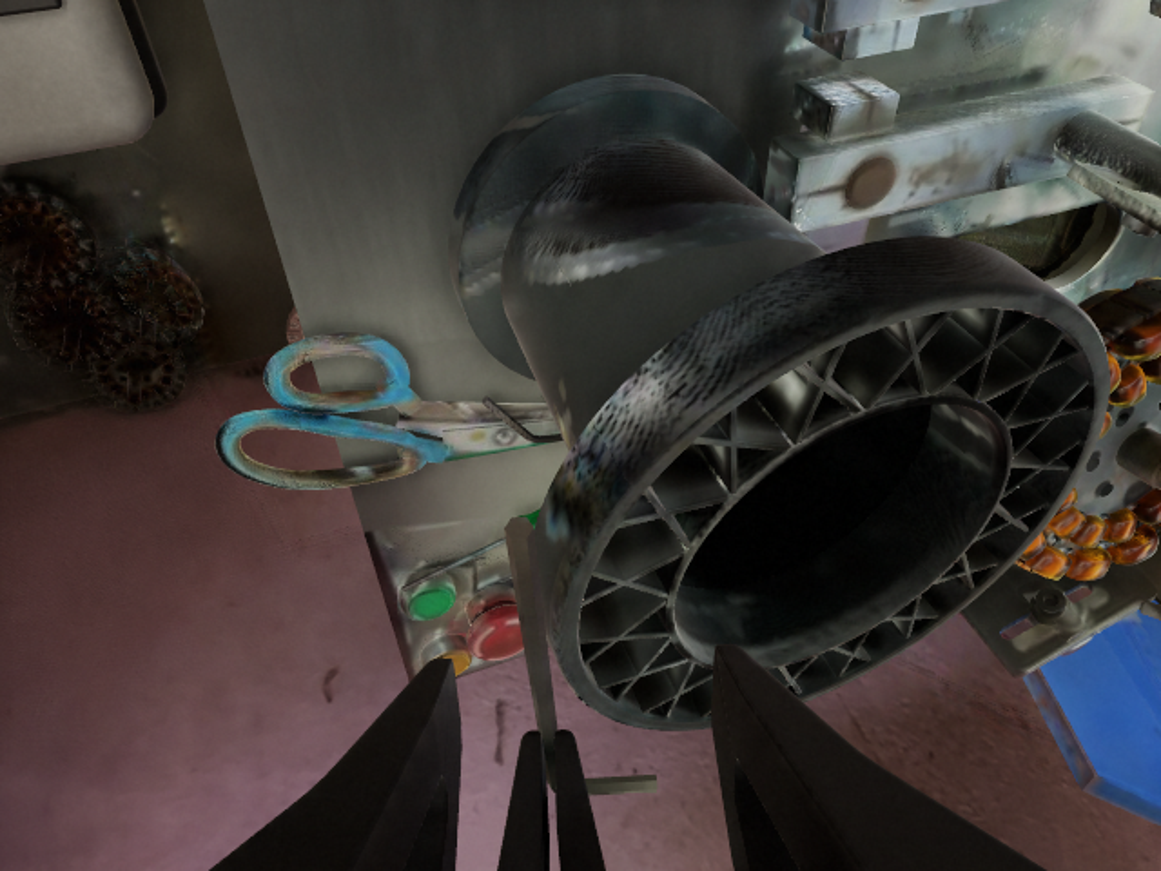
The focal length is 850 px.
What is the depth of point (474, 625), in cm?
45.5
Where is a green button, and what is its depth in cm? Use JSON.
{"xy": [439, 603], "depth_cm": 44.6}
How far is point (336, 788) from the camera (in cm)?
7.7
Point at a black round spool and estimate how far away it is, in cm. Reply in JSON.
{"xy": [862, 403], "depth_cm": 19.1}
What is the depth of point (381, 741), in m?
0.086
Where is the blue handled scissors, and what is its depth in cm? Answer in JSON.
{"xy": [312, 412], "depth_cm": 34.5}
